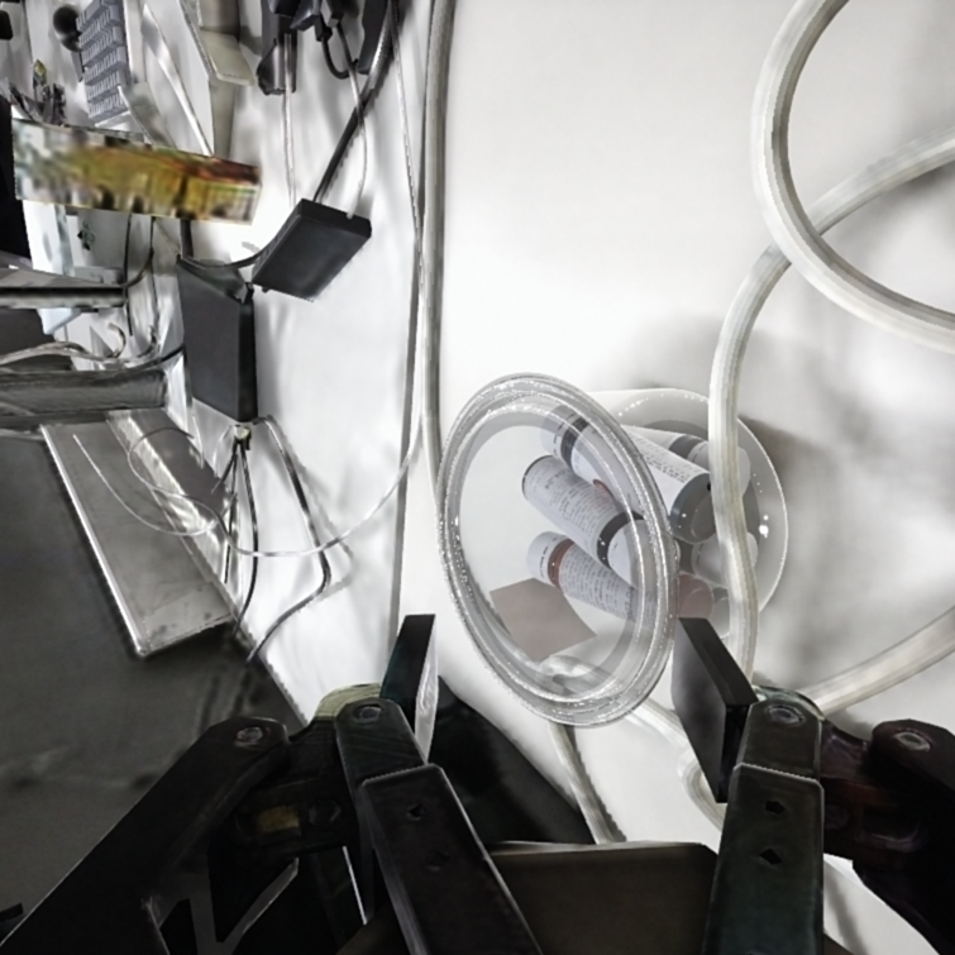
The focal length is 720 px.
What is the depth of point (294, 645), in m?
0.721
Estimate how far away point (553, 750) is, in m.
0.392
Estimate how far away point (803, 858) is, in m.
0.087
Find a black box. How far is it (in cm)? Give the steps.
Pixel: (282, 267)
Edges: (279, 229), (339, 271)
Span in the image = sqrt((339 - 279)^2 + (271 - 229)^2) = 73 px
Real span: about 4.9 cm
Distance from the camera = focal length * real span / span in the image = 720 * 4.9 / 73 = 48.3 cm
